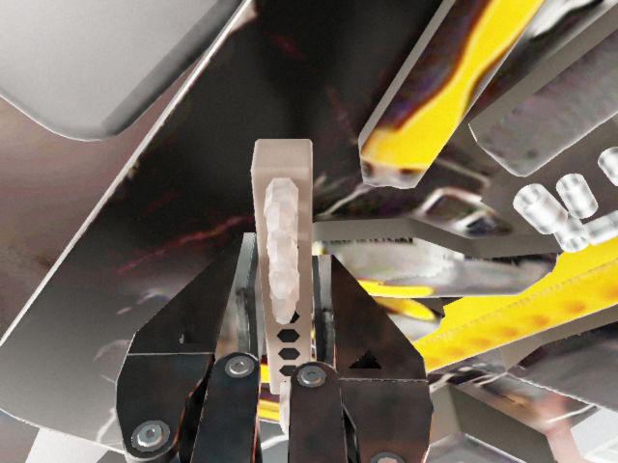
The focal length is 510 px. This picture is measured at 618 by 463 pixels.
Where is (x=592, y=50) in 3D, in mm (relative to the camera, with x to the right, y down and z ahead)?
(81, -52, 146)

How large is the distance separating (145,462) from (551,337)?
197 mm

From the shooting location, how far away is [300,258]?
0.114 meters

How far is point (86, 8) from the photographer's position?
1.472 feet

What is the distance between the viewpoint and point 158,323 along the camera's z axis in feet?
0.294

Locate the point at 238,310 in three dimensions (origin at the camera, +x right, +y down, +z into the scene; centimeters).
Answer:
(-1.5, 1.7, 11.0)

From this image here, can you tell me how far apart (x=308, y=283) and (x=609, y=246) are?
5.66 inches

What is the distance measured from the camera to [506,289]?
0.643ft

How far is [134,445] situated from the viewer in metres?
0.067

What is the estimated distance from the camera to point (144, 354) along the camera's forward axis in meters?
0.082

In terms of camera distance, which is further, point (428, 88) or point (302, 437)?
point (428, 88)

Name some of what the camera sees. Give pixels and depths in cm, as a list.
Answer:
- silver socket [532, 210]: 18.3 cm
- bit holder [273, 181]: 9.9 cm

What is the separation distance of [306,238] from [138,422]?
5.2 cm

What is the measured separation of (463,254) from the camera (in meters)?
0.198

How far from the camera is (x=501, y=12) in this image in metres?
0.137

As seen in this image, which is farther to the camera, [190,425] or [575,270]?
[575,270]

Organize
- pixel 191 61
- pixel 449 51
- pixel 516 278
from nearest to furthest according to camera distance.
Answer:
pixel 449 51 < pixel 516 278 < pixel 191 61

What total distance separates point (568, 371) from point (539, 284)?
0.151 feet
